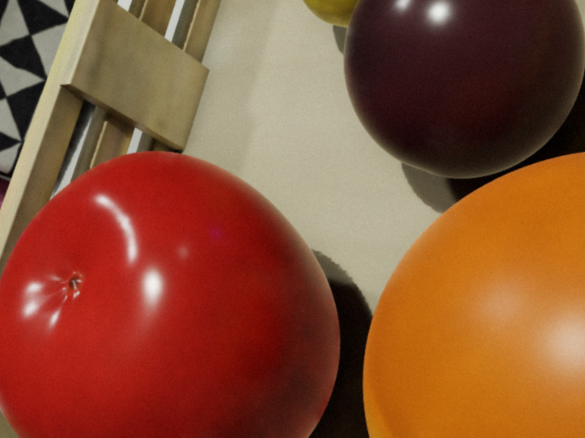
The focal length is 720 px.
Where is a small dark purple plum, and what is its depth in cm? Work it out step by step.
Position in the image: (489, 39)
Endpoints: (344, 75), (583, 75)
Span in the image = 583 - 344 = 239 px
True span ≈ 4.8 cm
Distance from the camera = focal length × true span / span in the image = 720 × 4.8 / 239 = 14.5 cm
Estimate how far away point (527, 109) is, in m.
0.14
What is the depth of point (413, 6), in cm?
13.9
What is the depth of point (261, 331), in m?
0.13
